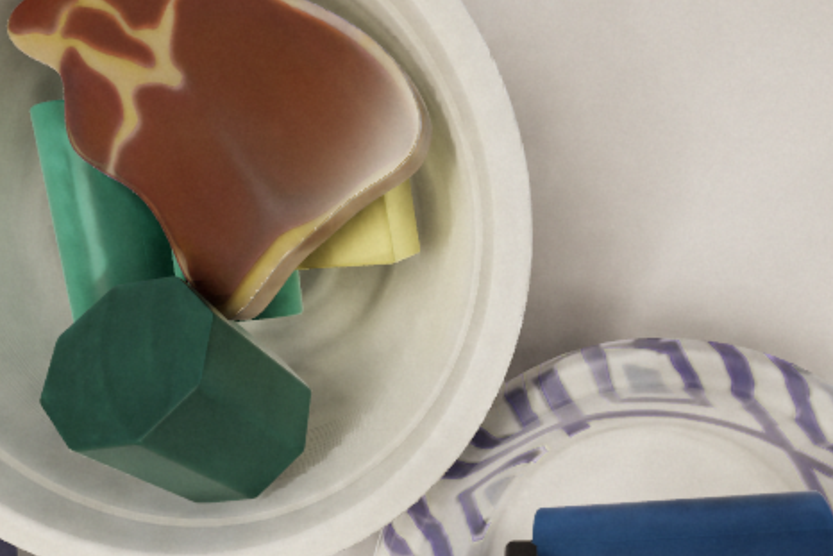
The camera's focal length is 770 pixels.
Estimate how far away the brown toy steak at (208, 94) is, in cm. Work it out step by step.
Actual size ≈ 5.7 cm
Opposite edges: (115, 180), (311, 1)
Apparent size = √((311 - 115)² + (180 - 1)²) = 265 px
Distance from the camera = focal length × actual size / apparent size = 770 × 5.7 / 265 = 16.6 cm
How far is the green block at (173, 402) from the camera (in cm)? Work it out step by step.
Actual size ≈ 5.4 cm
Opposite edges: (73, 322), (273, 482)
Apparent size = √((273 - 73)² + (482 - 322)²) = 256 px
Distance from the camera = focal length × actual size / apparent size = 770 × 5.4 / 256 = 16.2 cm
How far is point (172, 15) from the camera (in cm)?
16.2
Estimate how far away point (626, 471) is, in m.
0.223
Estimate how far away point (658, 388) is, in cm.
18.5
